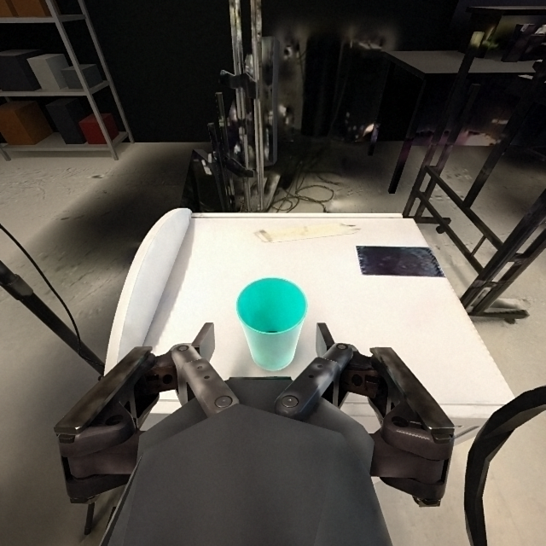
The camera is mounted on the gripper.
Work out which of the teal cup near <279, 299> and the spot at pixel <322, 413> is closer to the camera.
Of the teal cup near <279, 299> and the spot at pixel <322, 413>, the camera is closer to the spot at pixel <322, 413>.

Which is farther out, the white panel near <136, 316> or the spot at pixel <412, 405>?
Comparing the spot at pixel <412, 405> and the white panel near <136, 316>, the more distant object is the white panel near <136, 316>.

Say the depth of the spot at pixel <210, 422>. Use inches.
Along the camera's viewing axis, the spot at pixel <210, 422> is 2.8 in out.

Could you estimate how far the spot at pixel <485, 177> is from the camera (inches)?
The spot at pixel <485, 177> is at a depth of 40.1 in.

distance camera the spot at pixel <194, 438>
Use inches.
From where the picture was taken, the spot at pixel <194, 438> is about 2.6 in away.

